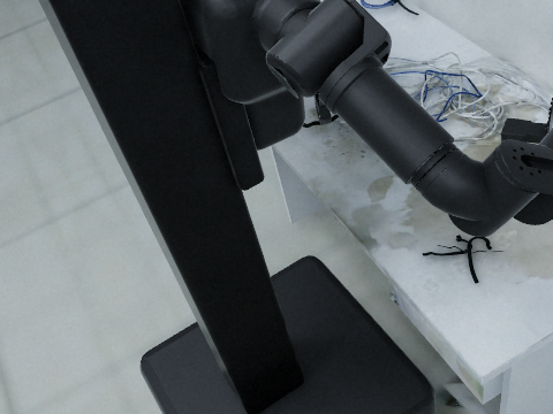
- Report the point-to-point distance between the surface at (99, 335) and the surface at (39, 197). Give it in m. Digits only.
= 0.81
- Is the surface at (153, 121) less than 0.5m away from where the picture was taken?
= No.
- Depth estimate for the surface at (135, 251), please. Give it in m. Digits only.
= 2.52
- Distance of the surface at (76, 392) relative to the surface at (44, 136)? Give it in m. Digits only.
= 1.38
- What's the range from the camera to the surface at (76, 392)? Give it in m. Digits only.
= 2.15
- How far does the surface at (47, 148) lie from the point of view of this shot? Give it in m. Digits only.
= 3.04
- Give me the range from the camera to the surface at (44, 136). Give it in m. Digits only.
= 3.11
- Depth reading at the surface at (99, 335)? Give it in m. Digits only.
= 2.29
